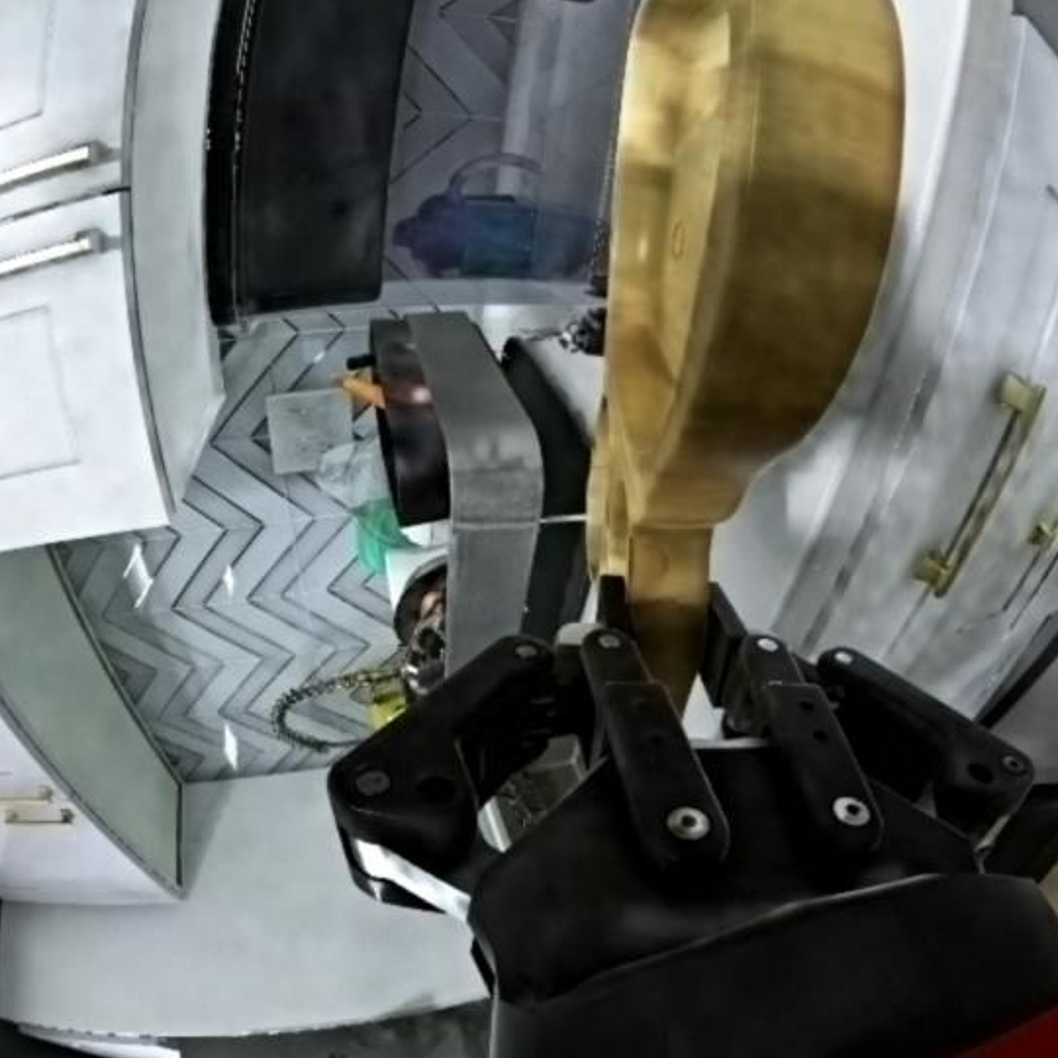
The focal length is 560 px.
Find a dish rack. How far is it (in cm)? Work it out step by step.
Location: (475, 422)
Edges: (393, 502), (546, 454)
Size in the image = sqrt((546 - 393)^2 + (502 - 454)^2) = 160 px
Real size ≈ 11.0 cm
Distance = focal length * real size / size in the image = 560 * 11.0 / 160 = 38.5 cm
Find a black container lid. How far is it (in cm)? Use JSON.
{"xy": [220, 283], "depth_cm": 18.8}
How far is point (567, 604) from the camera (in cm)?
52.8
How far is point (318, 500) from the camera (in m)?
0.81
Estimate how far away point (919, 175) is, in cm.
14.8
